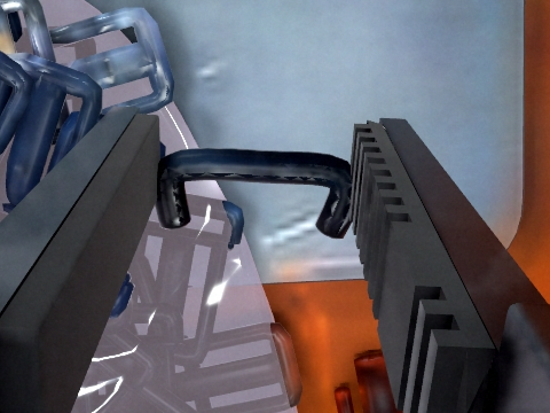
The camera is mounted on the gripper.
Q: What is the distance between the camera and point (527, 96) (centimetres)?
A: It's roughly 16.8 cm from the lens.
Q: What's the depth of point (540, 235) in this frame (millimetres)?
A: Estimated at 175 mm.
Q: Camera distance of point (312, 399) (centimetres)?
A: About 18.6 cm.
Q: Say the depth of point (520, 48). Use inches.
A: The camera is 6.3 in from point (520, 48).
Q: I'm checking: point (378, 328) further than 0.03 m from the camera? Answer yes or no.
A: yes
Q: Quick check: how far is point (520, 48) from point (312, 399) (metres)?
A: Looks like 0.103 m.
